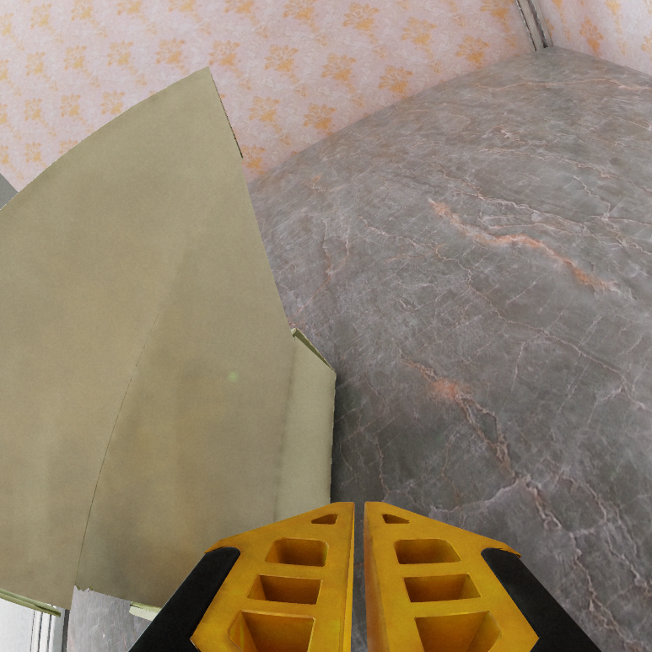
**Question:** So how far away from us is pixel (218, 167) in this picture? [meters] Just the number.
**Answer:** 0.119

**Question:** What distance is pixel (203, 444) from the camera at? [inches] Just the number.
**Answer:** 3.8

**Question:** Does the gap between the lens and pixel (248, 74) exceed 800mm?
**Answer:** No

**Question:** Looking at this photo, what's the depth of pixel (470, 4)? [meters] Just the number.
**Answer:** 0.450

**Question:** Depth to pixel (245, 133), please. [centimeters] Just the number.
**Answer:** 62.8

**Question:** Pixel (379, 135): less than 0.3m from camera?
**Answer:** No

